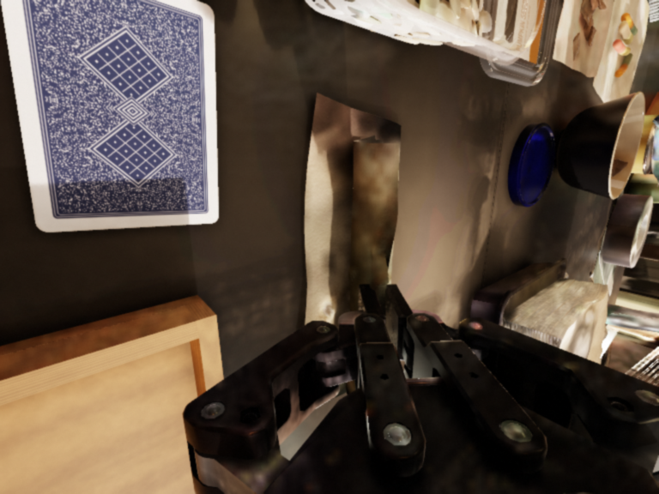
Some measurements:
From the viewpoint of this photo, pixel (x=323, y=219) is 19 centimeters away.
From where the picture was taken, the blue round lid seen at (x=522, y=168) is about 33 centimeters away.
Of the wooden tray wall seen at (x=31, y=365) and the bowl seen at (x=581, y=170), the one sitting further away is the bowl.
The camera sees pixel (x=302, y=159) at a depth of 17 centimeters.
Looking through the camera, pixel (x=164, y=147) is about 13 centimeters away.
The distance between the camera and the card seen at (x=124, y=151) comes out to 12 centimeters.
